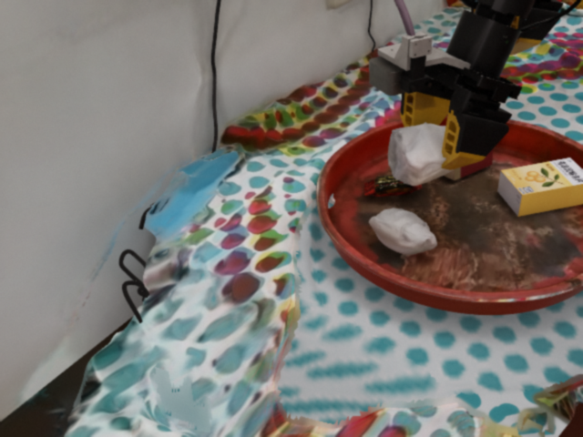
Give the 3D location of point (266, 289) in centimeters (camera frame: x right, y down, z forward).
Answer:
(-2.5, 7.1, 59.7)

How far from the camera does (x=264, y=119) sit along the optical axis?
32.07 inches

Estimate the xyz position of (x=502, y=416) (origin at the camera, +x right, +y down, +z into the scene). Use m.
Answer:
(0.173, 0.162, 0.485)

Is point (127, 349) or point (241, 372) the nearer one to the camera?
point (241, 372)

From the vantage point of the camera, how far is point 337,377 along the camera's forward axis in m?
0.559

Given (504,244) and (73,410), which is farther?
(73,410)

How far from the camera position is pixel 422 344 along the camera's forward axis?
544 millimetres

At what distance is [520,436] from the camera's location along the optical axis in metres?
0.481

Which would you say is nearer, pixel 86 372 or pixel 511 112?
pixel 86 372

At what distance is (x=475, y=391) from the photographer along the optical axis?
500 mm

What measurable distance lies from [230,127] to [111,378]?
356 millimetres

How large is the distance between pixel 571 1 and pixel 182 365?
952 mm

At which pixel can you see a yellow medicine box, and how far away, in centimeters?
(550,187), 65.0 centimeters

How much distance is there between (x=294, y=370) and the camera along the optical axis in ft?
1.900

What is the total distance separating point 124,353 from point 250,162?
27.2 centimetres

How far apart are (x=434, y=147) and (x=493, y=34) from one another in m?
0.117

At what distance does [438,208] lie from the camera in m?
0.686

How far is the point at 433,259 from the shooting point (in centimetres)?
61.8
